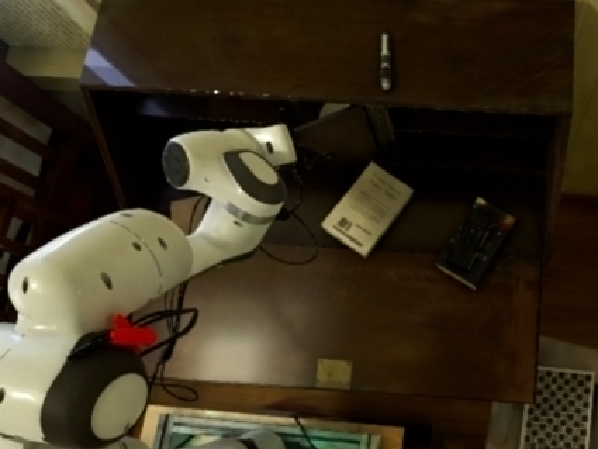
### closer one? the surface at column 52, row 434 / the black thick book near column 500, row 232
Tell me briefly.
That would be the surface at column 52, row 434.

### Can you measure the black thick book near column 500, row 232 to the checkered board near column 556, row 431, in centimetres? Tell me briefly.
My estimate is 58.6 cm.

### So how far away from us is the checkered board near column 556, row 431 in this picture, in centimetres? Tell me briefly.
Roughly 117.6 cm.

### Does the surface at column 151, row 399 fall at a range of less than 100 cm from the camera?
No

### How far back from the lens is the surface at column 484, row 6, in centimetres? Tell me briefly.
The camera is 105.1 cm from the surface at column 484, row 6.

### Who's closer to the camera, the surface at column 303, row 217 or the surface at column 231, row 197? Tell me briefly.
It looks like the surface at column 231, row 197 is nearer.

### Out of the surface at column 441, row 239 and the surface at column 34, row 394, which is closer in? Tell me briefly.
The surface at column 34, row 394, by the look of it.

